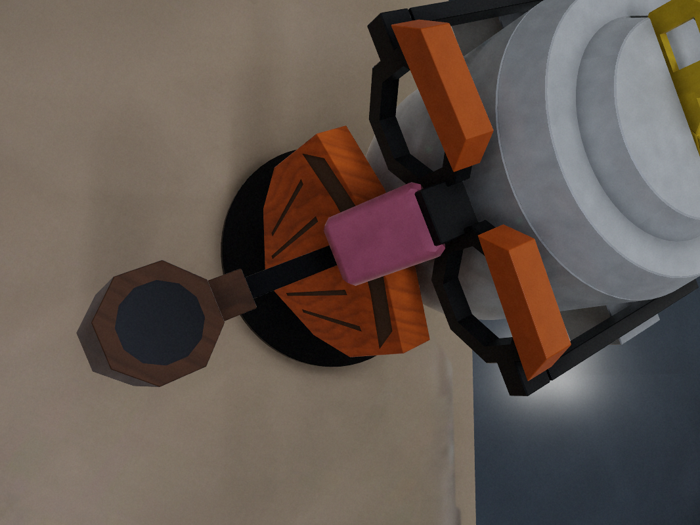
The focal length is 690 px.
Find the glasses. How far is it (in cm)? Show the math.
Location: (434, 230)
Edges: (377, 15), (568, 370)
Apparent span = sqrt((568 - 377)^2 + (370 - 15)^2) = 403 px
True span ≈ 9.4 cm
Depth = focal length * true span / apparent span = 690 * 9.4 / 403 = 16.1 cm
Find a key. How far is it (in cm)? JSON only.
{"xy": [688, 78], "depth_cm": 15.3}
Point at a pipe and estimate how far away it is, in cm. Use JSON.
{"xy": [159, 334], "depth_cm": 14.0}
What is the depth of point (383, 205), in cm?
15.7
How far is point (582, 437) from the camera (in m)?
1.585
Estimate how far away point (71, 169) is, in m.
0.272
